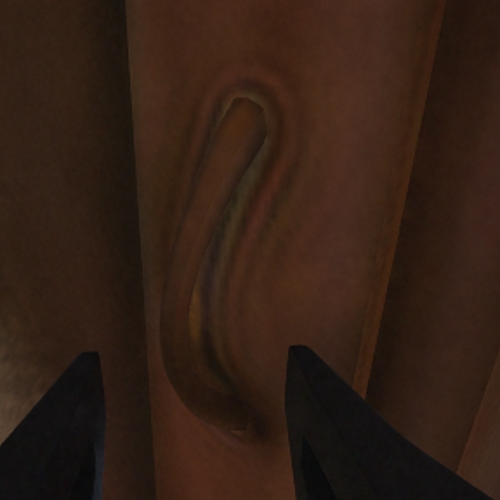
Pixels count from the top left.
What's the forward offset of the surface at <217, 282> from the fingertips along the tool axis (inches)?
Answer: 0.8 in.
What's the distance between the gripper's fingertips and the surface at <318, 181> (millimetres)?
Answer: 40 mm.
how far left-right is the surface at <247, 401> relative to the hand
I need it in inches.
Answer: Right: 0.5 in.
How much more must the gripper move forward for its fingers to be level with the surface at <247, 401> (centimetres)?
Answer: 1.4 cm.
